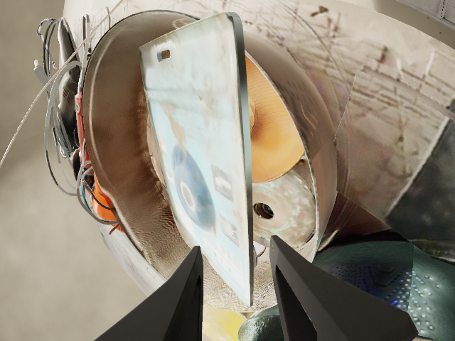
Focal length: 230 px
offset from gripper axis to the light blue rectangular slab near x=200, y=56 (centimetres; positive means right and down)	[-2, -9]
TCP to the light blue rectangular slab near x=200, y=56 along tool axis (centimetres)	3
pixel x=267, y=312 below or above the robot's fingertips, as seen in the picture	below
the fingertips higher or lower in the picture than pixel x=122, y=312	higher
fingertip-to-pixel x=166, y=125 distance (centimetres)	12
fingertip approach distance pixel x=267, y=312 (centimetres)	1
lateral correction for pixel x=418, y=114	right
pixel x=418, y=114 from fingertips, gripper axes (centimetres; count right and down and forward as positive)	[11, -7, 2]
